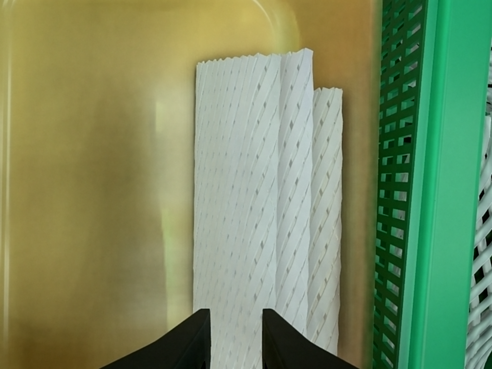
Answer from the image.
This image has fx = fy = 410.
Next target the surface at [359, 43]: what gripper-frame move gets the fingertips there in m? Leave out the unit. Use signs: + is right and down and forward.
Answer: (0.044, -0.078, 0.062)
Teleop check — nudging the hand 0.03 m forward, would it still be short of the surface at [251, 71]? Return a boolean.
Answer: True
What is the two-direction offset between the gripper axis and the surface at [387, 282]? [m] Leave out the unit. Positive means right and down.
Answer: (0.063, 0.018)
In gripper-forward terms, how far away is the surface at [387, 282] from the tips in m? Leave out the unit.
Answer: 0.058
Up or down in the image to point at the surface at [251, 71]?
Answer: up
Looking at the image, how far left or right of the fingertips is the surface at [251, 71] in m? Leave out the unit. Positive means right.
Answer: 0.005
